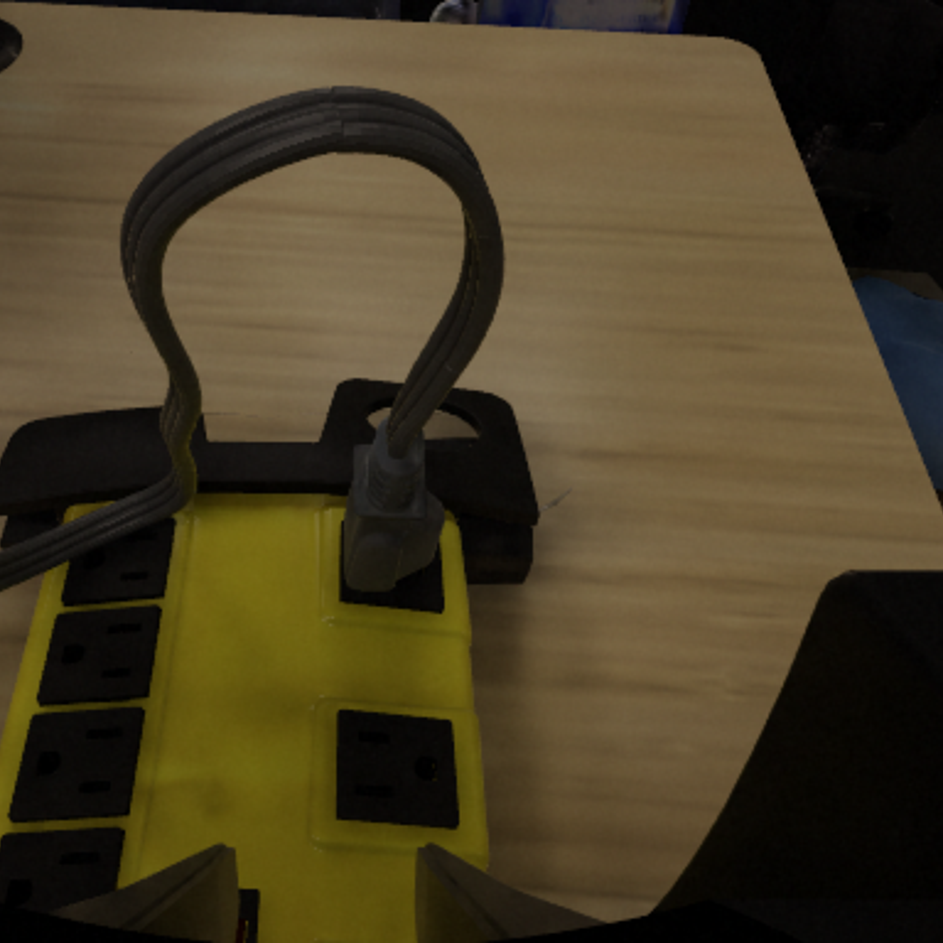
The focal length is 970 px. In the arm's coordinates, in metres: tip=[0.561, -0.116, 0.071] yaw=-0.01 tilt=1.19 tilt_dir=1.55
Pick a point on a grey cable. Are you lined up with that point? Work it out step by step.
Grey cable: at (318, 116)
Spot straight below the gripper: below the picture
Offset right in the picture ≈ -0.001 m
Offset up in the picture ≈ 0.077 m
Picture right, in the arm's axes = (cos(yaw), sin(yaw)) = (cos(-0.01), sin(-0.01)) = (1.000, -0.010)
Picture up, in the arm's axes = (-sin(yaw), cos(yaw)) = (0.010, 1.000)
Move = offset right × picture right + offset up × picture up = -0.001 × (1.000, -0.010) + 0.077 × (0.010, 1.000) = (0.000, 0.077) m
New position = tip + move = (0.561, -0.116) + (0.000, 0.077) = (0.561, -0.039) m
Distance to move = √(0.000² + 0.077²) = 0.077 m
Lined up (within 0.02 m)? 0.077 ≥ 0.02, so no
